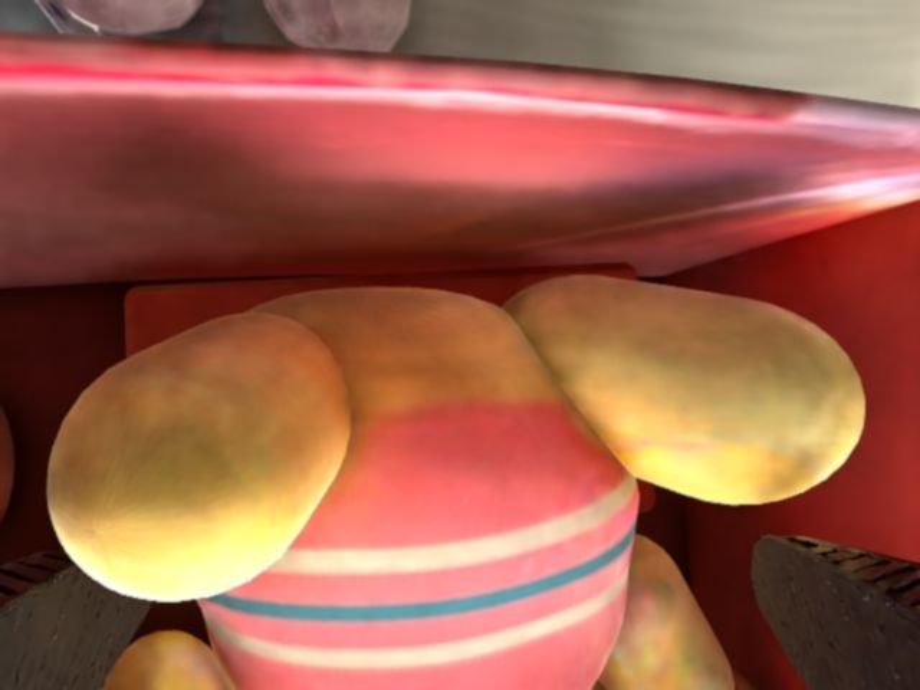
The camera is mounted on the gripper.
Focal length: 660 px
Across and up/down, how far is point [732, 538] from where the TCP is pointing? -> Right by 0.078 metres, down by 0.036 metres.
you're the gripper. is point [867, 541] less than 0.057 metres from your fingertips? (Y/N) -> N.
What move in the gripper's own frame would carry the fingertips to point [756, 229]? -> Right by 0.068 metres, up by 0.050 metres, forward by 0.038 metres.
